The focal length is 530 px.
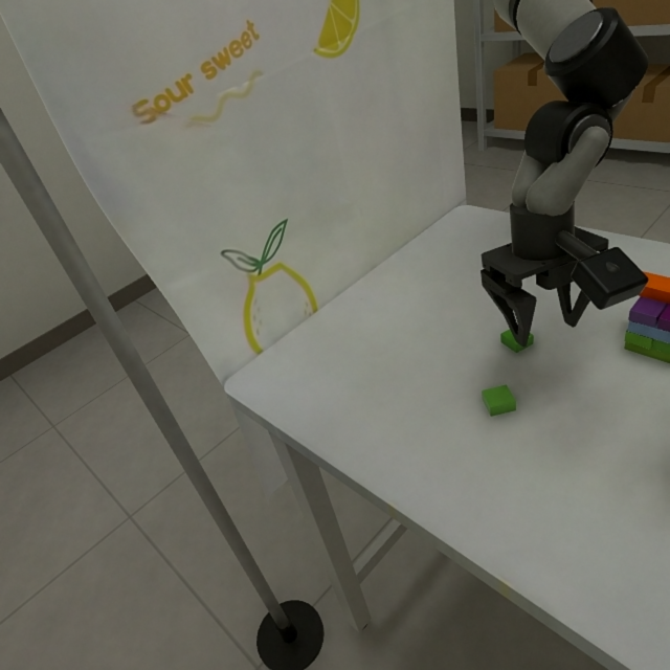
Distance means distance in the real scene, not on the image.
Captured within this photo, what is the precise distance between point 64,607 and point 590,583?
1355 mm

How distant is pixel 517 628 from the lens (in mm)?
1095

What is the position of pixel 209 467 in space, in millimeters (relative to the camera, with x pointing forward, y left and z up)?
(1603, 377, -399)

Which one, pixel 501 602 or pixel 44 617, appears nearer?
pixel 501 602

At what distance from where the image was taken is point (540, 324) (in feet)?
2.28

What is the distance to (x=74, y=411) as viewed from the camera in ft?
6.37

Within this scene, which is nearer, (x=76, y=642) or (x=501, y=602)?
(x=501, y=602)

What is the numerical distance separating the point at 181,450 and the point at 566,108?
0.64 meters

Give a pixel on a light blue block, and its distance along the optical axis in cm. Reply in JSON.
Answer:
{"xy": [631, 327], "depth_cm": 60.3}

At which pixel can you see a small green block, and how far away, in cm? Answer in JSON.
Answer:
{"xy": [498, 398], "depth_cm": 59.1}

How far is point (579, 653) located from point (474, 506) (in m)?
0.78

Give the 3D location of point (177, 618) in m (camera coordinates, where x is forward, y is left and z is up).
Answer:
(1.257, 0.372, -0.669)

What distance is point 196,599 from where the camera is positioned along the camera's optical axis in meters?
1.28

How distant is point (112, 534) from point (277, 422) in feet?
3.59

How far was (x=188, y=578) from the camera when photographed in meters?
1.33

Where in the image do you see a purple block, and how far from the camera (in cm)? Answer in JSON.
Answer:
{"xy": [649, 308], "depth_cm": 58.8}

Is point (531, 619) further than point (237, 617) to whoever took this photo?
No

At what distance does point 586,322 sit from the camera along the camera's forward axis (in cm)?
68.0

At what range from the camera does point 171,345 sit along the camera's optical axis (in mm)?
2148

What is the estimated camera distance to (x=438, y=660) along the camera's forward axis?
1.08 metres
